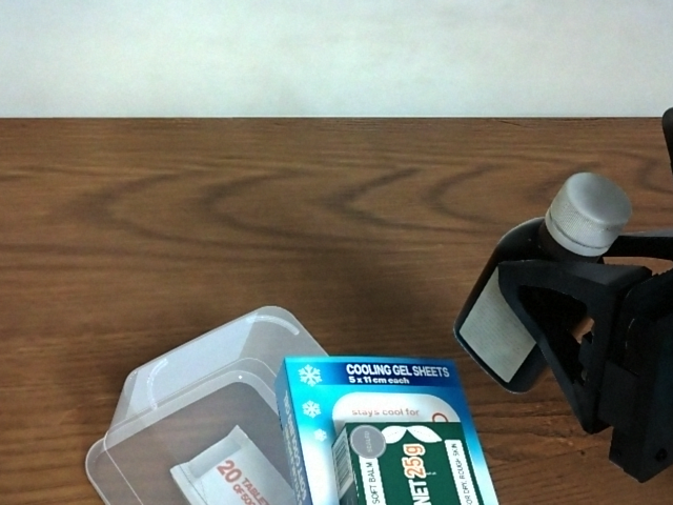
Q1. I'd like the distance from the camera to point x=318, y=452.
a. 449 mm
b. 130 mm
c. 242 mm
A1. a.

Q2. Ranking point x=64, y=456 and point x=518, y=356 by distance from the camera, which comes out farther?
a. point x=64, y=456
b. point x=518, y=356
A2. a.

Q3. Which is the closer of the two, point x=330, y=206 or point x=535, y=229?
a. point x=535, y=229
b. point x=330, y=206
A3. a.

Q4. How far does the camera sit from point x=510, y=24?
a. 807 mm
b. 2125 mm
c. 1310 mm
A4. a.

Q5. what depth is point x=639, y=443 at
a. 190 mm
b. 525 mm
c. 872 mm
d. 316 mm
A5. d.

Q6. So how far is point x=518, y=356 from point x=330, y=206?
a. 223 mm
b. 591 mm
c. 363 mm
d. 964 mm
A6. c.

